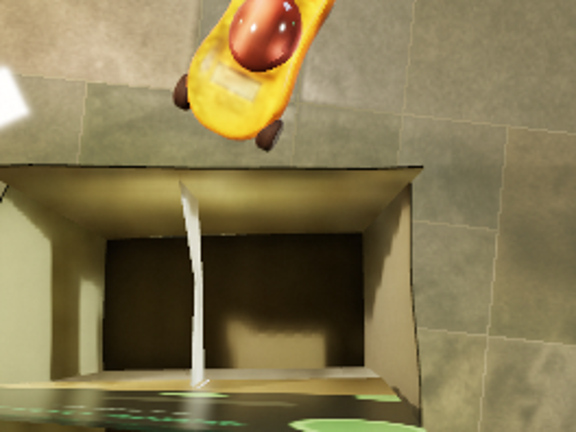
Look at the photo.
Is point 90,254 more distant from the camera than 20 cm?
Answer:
Yes
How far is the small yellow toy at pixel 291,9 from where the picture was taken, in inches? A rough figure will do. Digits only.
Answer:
11
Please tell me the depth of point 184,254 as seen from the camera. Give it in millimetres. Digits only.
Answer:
288
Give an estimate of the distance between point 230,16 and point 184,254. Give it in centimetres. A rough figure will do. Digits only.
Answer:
9
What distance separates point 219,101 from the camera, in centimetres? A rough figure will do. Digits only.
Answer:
28
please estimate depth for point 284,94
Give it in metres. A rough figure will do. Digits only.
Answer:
0.28
